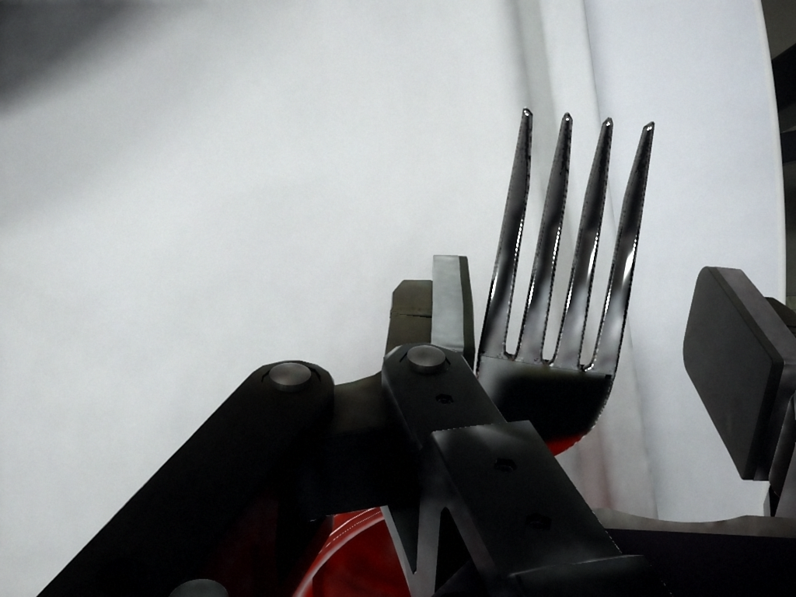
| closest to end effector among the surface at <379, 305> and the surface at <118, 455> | The surface at <379, 305>. |
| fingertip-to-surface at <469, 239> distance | 10.0 cm. |
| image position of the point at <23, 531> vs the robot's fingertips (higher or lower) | Lower. |
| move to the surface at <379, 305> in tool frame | Left: 4.2 cm, down: 4.4 cm and forward: 8.6 cm. |
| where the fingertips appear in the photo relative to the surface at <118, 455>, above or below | Above. |
